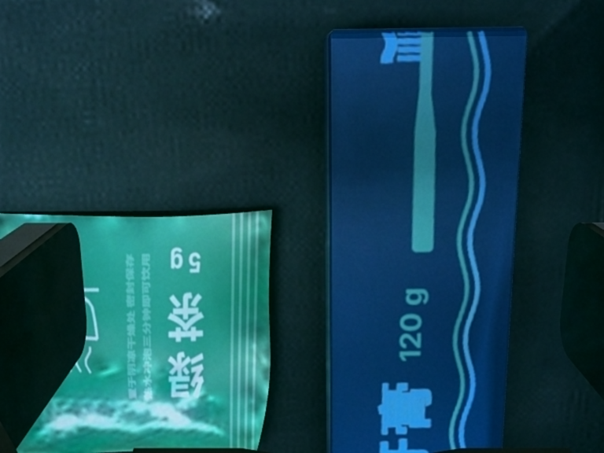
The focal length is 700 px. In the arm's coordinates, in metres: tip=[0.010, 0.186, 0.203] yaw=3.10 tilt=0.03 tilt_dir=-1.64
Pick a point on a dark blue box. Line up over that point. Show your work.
Dark blue box: pixel (404, 220)
Spot straight below the gripper: (312, 163)
Error right in the picture ~ 0.025 m
Error up in the picture ~ -0.009 m
Picture right, in the arm's axes = (cos(yaw), sin(yaw)) = (cos(3.10), sin(3.10)) = (-0.999, 0.042)
Picture up, in the arm's axes = (-sin(yaw), cos(yaw)) = (-0.042, -0.999)
Move = error right * picture right + error up * picture up = 0.025 * (-0.999, 0.042) + (-0.009) * (-0.042, -0.999) = (-0.025, 0.010) m
Target = tip + move = (0.010, 0.186) + (-0.025, 0.010) = (-0.015, 0.196) m
Distance to move = sqrt((-0.025)**2 + 0.010**2) = 0.027 m
Lined up before the move (within 0.02 m)? 0.027 >= 0.02, so no
